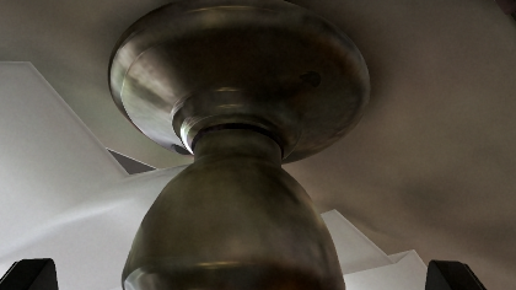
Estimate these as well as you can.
up or down in the cam view to aim at the spot at (x=436, y=102)
a) up b) down
-> a
Determine whether the gripper is lined up with the spot at (x=402, y=21) to a tolerance of 2 in.
a) Yes b) No
-> b
how far up or down should you move the gripper, in its own frame, to line up on the spot at (x=97, y=37)?
a) up 2 in b) down 2 in
-> a
Q: lateral offset of the spot at (x=436, y=102) from the end effector's fingertips.
a) left 2 in b) right 2 in
-> b
What is the remaining forward travel for the fingers to reach the spot at (x=436, y=102)?
a) 2 in b) 1 in
-> b
